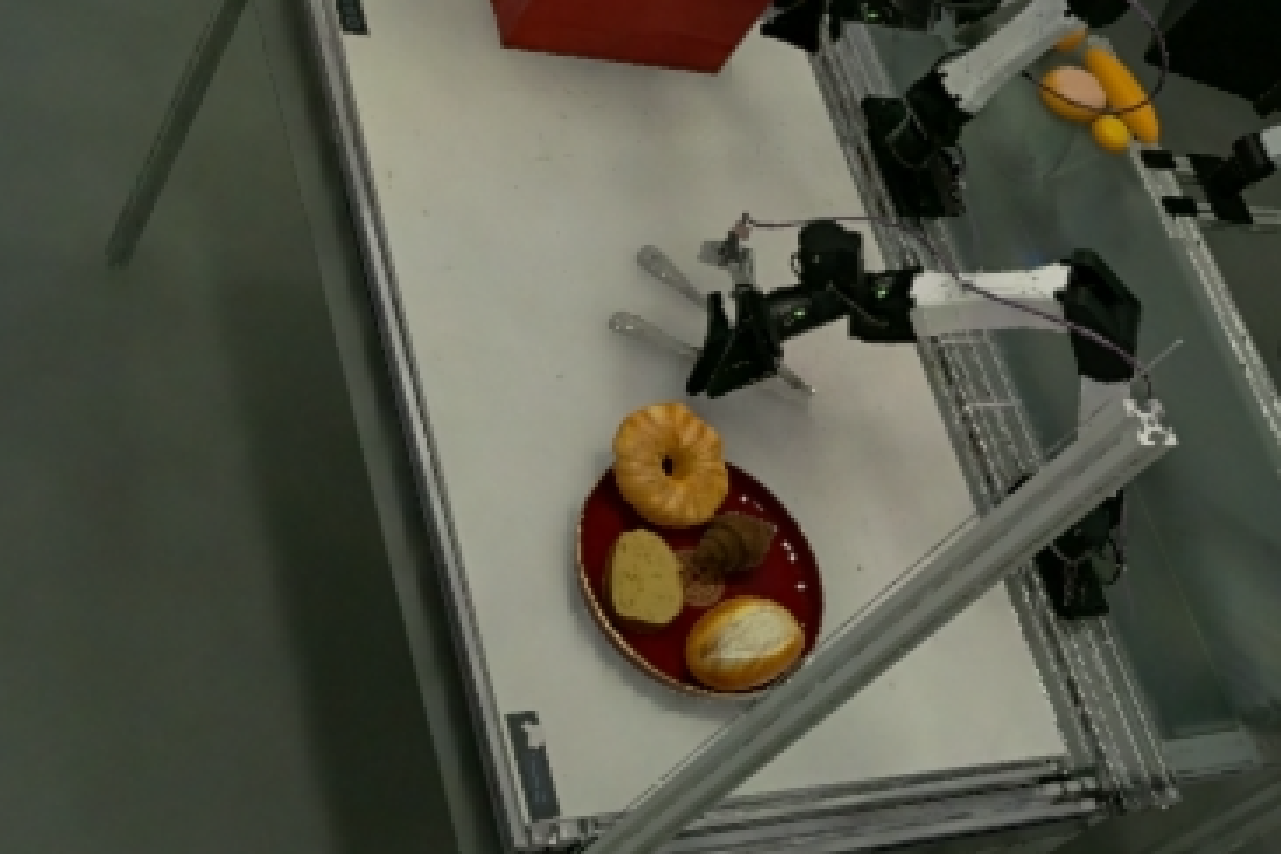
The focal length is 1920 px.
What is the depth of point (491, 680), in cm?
191.2
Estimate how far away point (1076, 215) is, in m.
2.816
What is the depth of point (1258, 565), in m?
2.591
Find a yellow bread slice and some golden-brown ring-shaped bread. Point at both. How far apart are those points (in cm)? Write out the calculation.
Yellow bread slice: pixel (631, 568), depth ~ 203.4 cm
Golden-brown ring-shaped bread: pixel (705, 484), depth ~ 212.0 cm
Difference in the image plane ~ 11.2 cm
Depth difference = 212.0 - 203.4 = 8.6 cm
Distance = sqrt(difference in the image plane**2 + depth difference**2) = sqrt(11.2**2 + 8.6**2) = 14.1 cm
